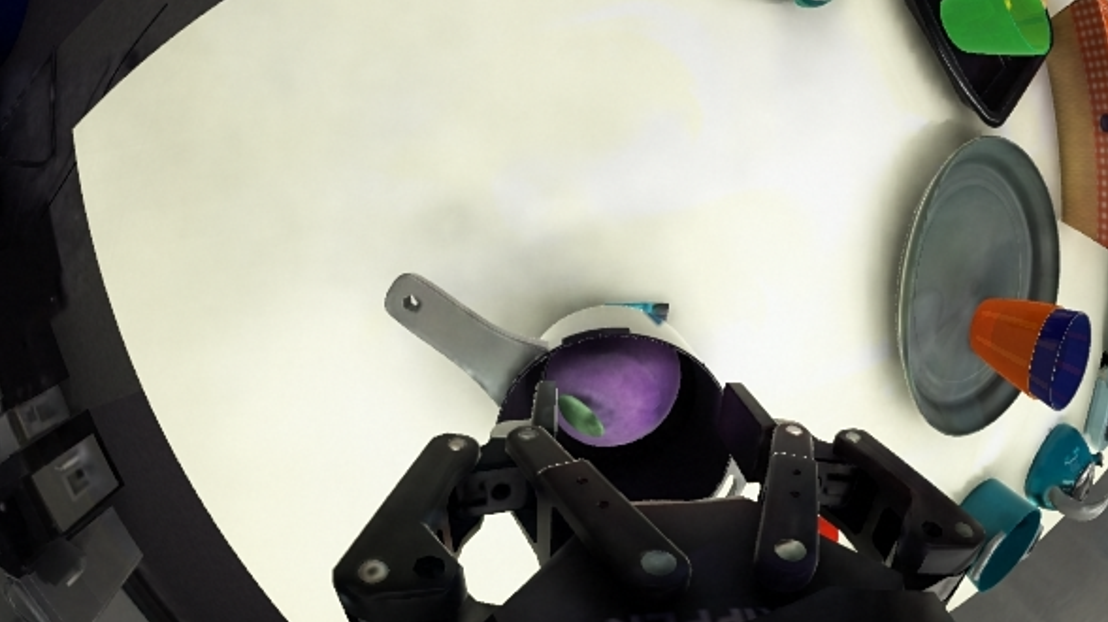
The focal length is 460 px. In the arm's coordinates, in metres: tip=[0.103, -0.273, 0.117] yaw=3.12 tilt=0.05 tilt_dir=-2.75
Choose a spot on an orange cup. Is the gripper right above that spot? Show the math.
Orange cup: at (1014, 334)
Going straight down, the gripper lands at: (622, 367)
Offset right in the image ≈ 0.326 m
Offset up in the image ≈ 0.009 m
Image right, in the arm's axes = (cos(yaw), sin(yaw)) = (cos(3.12), sin(3.12)) = (-1.000, 0.022)
Image up, in the arm's axes = (-sin(yaw), cos(yaw)) = (-0.022, -1.000)
Move = offset right * image right + offset up * image up = 0.326 * (-1.000, 0.022) + 0.009 * (-0.022, -1.000) = (-0.326, -0.002) m
New position = tip + move = (0.103, -0.273) + (-0.326, -0.002) = (-0.223, -0.275) m
Length of the move = sqrt((-0.326)^2 + (-0.002)^2) = 0.326 m
Lined up (within 0.02 m)? 0.326 >= 0.02, so no
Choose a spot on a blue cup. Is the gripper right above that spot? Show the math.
Blue cup: at (1059, 328)
Going straight down, the gripper lands at: (622, 367)
Offset right in the image ≈ 0.331 m
Offset up in the image ≈ 0.025 m
Image right, in the arm's axes = (cos(yaw), sin(yaw)) = (cos(3.12), sin(3.12)) = (-1.000, 0.022)
Image up, in the arm's axes = (-sin(yaw), cos(yaw)) = (-0.022, -1.000)
Move = offset right * image right + offset up * image up = 0.331 * (-1.000, 0.022) + 0.025 * (-0.022, -1.000) = (-0.332, -0.018) m
New position = tip + move = (0.103, -0.273) + (-0.332, -0.018) = (-0.229, -0.291) m
Length of the move = sqrt((-0.332)^2 + (-0.018)^2) = 0.332 m
Lined up (within 0.02 m)? 0.332 >= 0.02, so no
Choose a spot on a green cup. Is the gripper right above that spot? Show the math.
Green cup: at (961, 29)
Going straight down, the gripper lands at: (622, 367)
Offset right in the image ≈ 0.290 m
Offset up in the image ≈ 0.243 m
Image right, in the arm's axes = (cos(yaw), sin(yaw)) = (cos(3.12), sin(3.12)) = (-1.000, 0.022)
Image up, in the arm's axes = (-sin(yaw), cos(yaw)) = (-0.022, -1.000)
Move = offset right * image right + offset up * image up = 0.290 * (-1.000, 0.022) + 0.243 * (-0.022, -1.000) = (-0.295, -0.237) m
New position = tip + move = (0.103, -0.273) + (-0.295, -0.237) = (-0.192, -0.510) m
Length of the move = sqrt((-0.295)^2 + (-0.237)^2) = 0.378 m
Lined up (within 0.02 m)? 0.378 >= 0.02, so no
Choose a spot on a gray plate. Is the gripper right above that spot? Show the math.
Gray plate: at (997, 255)
Going straight down, the gripper lands at: (622, 367)
Offset right in the image ≈ 0.368 m
Offset up in the image ≈ 0.065 m
Image right, in the arm's axes = (cos(yaw), sin(yaw)) = (cos(3.12), sin(3.12)) = (-1.000, 0.022)
Image up, in the arm's axes = (-sin(yaw), cos(yaw)) = (-0.022, -1.000)
Move = offset right * image right + offset up * image up = 0.368 * (-1.000, 0.022) + 0.065 * (-0.022, -1.000) = (-0.369, -0.057) m
New position = tip + move = (0.103, -0.273) + (-0.369, -0.057) = (-0.266, -0.330) m
Length of the move = sqrt((-0.369)^2 + (-0.057)^2) = 0.373 m
Lined up (within 0.02 m)? 0.373 >= 0.02, so no
